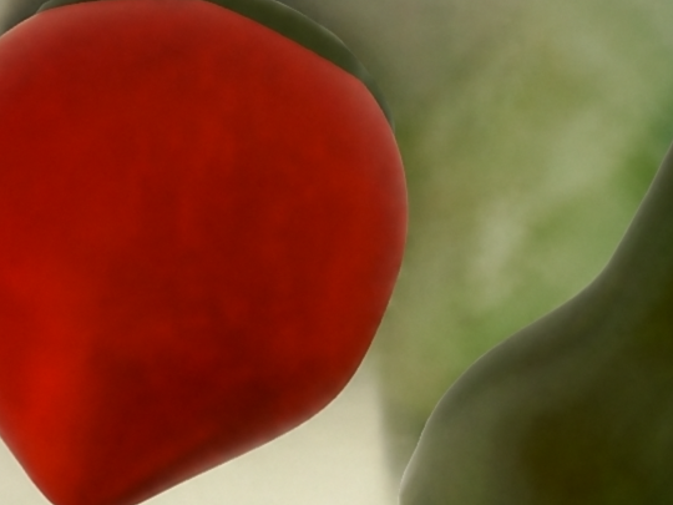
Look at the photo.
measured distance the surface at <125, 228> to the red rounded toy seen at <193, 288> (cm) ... 0.7
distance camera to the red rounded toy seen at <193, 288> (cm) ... 10.7
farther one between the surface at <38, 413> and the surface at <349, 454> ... surface at <349, 454>
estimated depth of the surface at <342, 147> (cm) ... 11.7
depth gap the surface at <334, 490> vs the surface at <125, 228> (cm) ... 7.4
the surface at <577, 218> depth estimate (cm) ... 15.8
